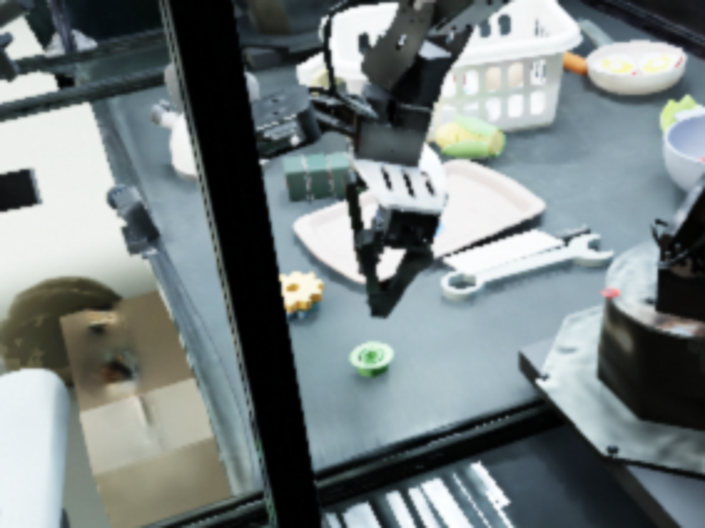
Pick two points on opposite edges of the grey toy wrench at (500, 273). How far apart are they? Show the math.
True size: about 14.5 cm
Edge pixels: (441, 289), (592, 250)
Apparent size = sqrt((592 - 441)^2 + (289 - 250)^2) = 156 px
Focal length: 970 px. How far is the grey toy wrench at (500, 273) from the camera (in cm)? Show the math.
Depth = focal length * true size / apparent size = 970 * 14.5 / 156 = 90.2 cm
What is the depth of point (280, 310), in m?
0.363
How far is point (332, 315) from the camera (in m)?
0.853
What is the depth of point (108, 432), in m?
1.526
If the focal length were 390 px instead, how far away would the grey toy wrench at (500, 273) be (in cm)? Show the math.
Depth = focal length * true size / apparent size = 390 * 14.5 / 156 = 36.2 cm
